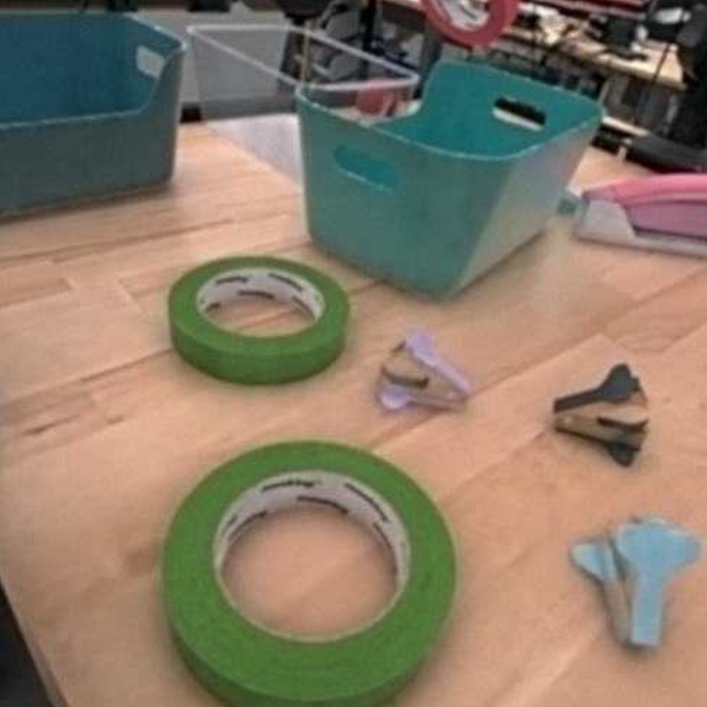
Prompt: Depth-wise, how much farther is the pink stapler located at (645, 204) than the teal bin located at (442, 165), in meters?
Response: Close to 0.183 m.

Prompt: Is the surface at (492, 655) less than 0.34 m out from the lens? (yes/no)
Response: yes

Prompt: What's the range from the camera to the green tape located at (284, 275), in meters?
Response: Around 0.432 m.

